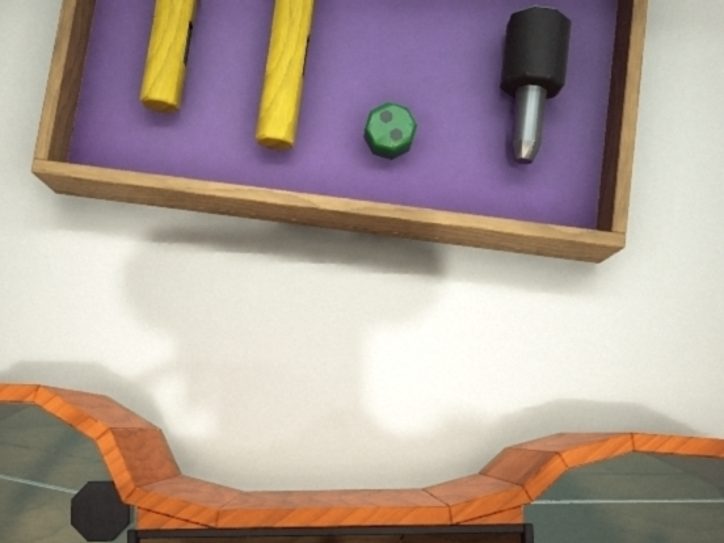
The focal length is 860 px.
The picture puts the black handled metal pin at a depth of 240 mm.
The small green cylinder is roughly 14 mm across.
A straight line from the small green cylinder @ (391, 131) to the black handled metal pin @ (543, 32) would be 50 mm long.
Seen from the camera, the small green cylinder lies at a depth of 246 mm.
